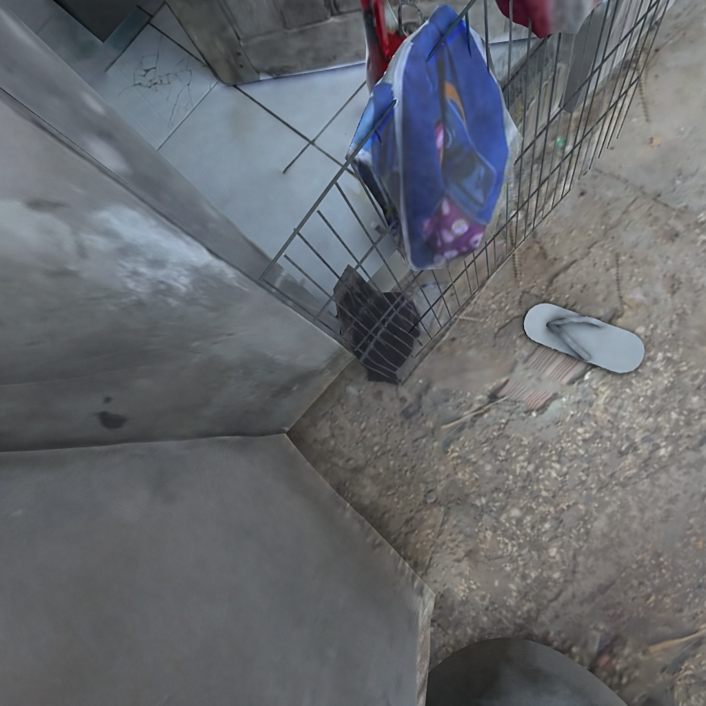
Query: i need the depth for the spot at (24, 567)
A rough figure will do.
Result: 11 inches
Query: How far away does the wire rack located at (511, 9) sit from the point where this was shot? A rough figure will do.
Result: 16 inches
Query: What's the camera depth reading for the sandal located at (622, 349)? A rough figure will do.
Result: 33 inches
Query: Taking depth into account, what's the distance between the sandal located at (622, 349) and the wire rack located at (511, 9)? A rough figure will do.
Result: 27 inches
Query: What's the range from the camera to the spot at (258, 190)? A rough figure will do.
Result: 37 inches
